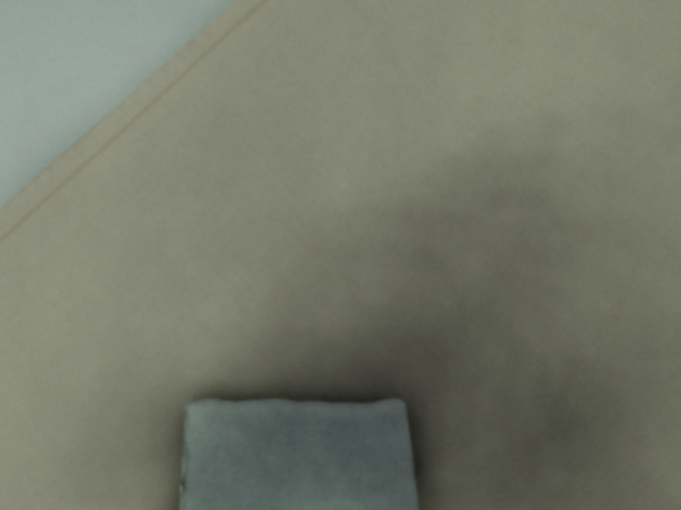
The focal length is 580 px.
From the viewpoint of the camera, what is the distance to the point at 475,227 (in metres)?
0.198

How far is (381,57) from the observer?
0.210 metres

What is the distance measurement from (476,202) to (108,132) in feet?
0.422

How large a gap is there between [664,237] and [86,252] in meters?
0.191

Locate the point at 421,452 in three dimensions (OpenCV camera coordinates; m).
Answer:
(0.025, 0.061, 0.180)

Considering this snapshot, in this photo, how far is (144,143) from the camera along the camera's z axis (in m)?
0.197

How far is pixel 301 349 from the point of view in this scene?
185mm

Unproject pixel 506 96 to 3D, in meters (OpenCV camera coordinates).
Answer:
(0.057, -0.055, 0.210)

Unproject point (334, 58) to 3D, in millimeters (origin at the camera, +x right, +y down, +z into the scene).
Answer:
(-3, -70, 209)

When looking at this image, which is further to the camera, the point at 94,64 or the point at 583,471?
the point at 94,64

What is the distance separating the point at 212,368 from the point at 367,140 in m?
0.093

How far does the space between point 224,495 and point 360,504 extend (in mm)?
40

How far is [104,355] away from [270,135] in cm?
9.2

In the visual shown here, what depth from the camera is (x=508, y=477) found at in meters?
0.181

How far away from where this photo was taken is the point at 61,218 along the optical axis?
189 mm

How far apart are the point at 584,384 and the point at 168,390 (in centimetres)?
13.0

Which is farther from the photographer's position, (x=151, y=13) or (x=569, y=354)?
(x=151, y=13)

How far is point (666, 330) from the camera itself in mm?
194

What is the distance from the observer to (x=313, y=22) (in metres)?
0.212

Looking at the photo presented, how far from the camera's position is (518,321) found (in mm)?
192
